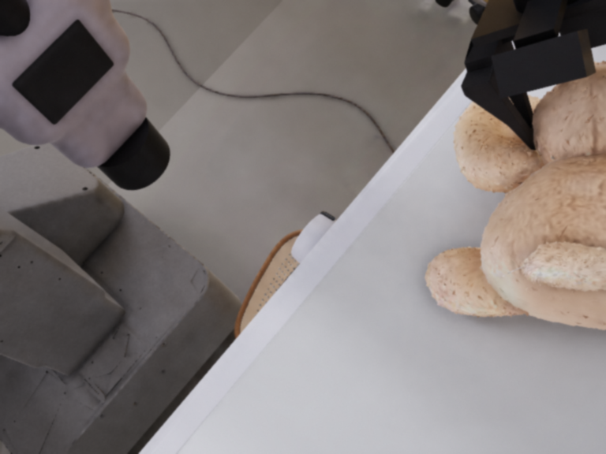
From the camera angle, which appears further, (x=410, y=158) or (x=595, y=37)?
(x=410, y=158)

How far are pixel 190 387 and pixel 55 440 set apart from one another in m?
0.32

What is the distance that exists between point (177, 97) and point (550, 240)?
5.222 ft

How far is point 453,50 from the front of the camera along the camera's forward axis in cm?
166.9

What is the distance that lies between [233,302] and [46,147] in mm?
512

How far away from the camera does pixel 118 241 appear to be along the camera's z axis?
139.5 centimetres

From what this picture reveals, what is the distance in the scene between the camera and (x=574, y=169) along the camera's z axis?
408 mm

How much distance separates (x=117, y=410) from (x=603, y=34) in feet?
3.73

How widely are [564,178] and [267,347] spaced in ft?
0.87

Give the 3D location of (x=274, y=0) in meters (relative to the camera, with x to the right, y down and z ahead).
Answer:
(-0.083, -0.652, 1.917)

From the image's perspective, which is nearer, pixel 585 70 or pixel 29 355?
pixel 585 70

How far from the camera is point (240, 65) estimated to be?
1843 mm

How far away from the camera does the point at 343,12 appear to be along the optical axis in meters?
1.82

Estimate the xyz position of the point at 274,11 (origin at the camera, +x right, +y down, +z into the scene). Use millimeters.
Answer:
(-80, -614, 1897)

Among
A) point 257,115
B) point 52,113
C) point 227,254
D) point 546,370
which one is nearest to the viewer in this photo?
point 546,370

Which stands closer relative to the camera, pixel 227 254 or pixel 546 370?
pixel 546 370

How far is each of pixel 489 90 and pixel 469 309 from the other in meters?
0.15

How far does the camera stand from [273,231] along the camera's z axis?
1.58 m

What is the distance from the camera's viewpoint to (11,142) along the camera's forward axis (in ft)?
6.42

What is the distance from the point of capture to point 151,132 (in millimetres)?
1172

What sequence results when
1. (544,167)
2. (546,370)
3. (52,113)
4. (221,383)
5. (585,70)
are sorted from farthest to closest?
1. (52,113)
2. (221,383)
3. (546,370)
4. (544,167)
5. (585,70)

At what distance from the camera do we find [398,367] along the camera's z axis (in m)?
0.51

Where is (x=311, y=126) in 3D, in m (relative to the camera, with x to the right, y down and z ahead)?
(0.021, -0.254, 1.687)
